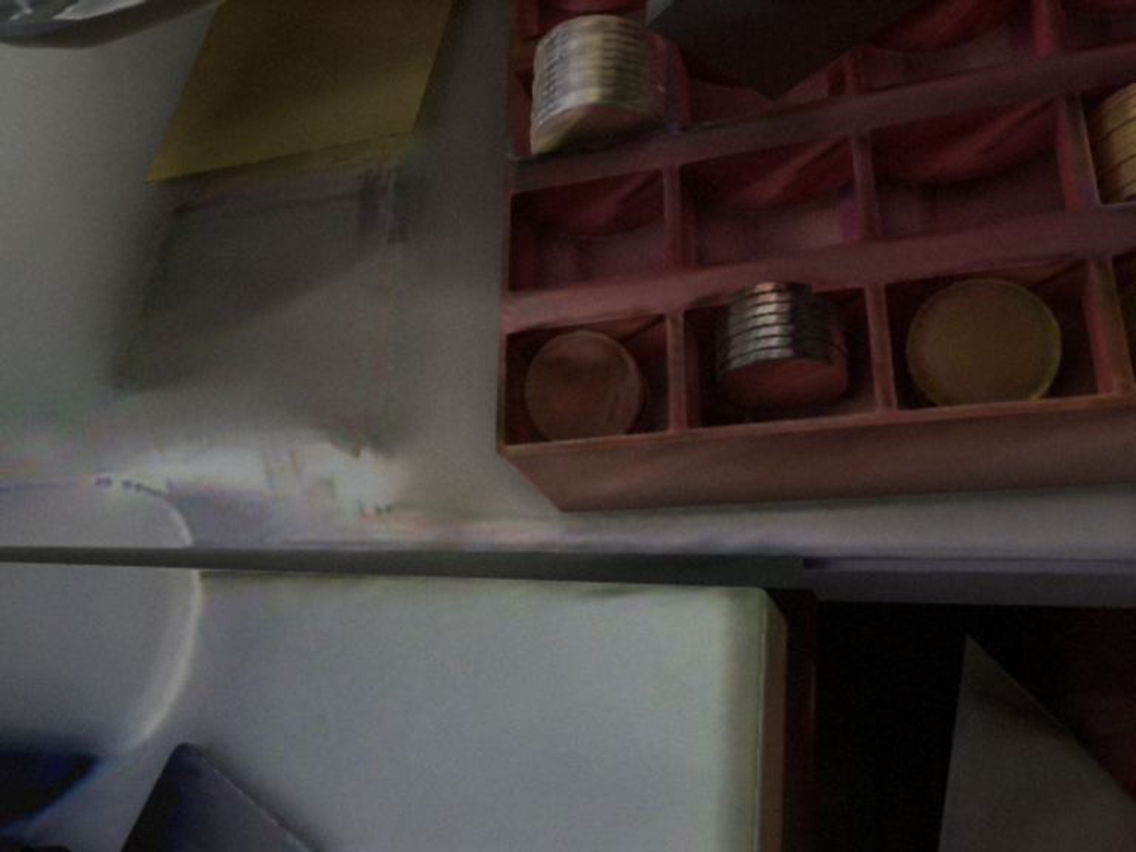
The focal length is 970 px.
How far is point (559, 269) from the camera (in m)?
0.17
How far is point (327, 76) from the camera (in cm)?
23.1
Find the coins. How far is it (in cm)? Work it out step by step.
Pixel: (624, 56)
Endpoints: (532, 85), (666, 81)
Span in the image = √((666 - 532)² + (85 - 81)²) = 134 px
Actual span ≈ 2.3 cm
Depth = focal length · actual span / span in the image = 970 · 2.3 / 134 = 16.6 cm
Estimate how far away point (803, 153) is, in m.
0.15
